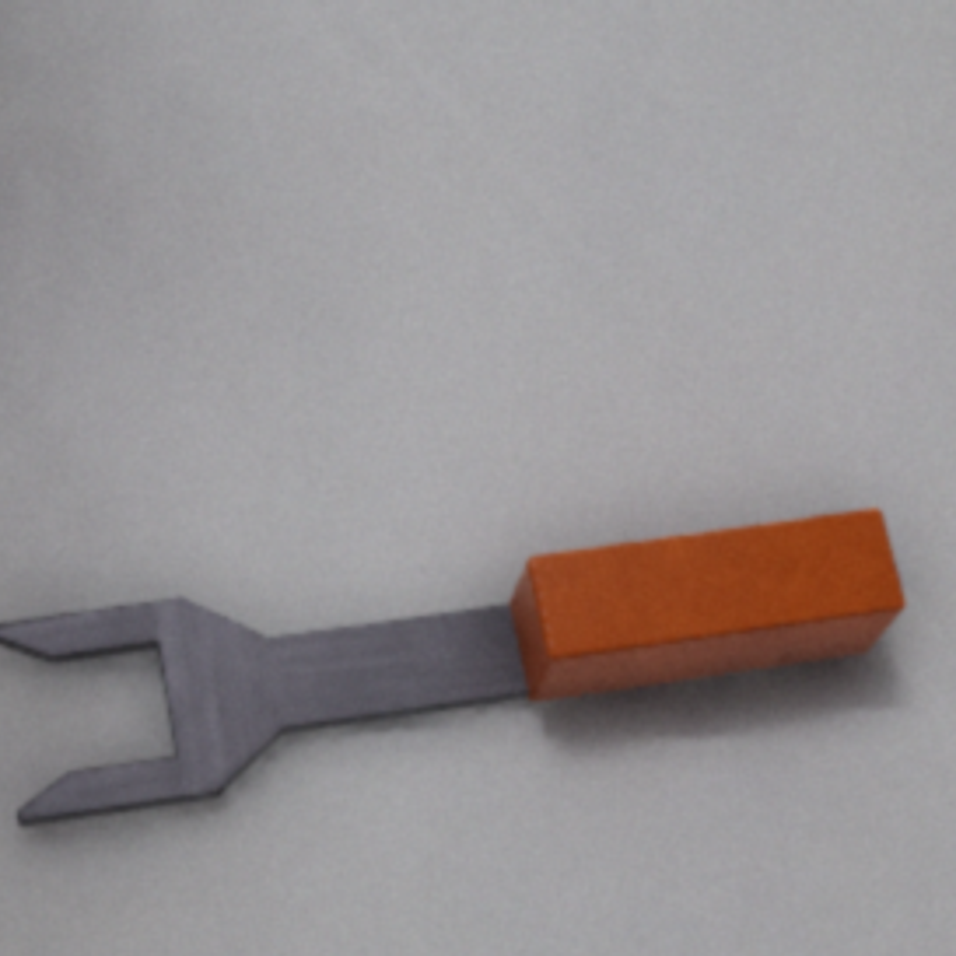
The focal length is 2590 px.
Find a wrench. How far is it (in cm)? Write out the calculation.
Pixel: (467, 660)
Endpoints: (168, 702), (903, 597)
Apparent size = √((903 − 168)² + (702 − 597)²) = 742 px
Actual size ≈ 10.6 cm
Distance from the camera = focal length × actual size / apparent size = 2590 × 10.6 / 742 = 37.0 cm
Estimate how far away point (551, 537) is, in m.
0.388
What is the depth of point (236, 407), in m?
0.389
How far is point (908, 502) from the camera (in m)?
0.396
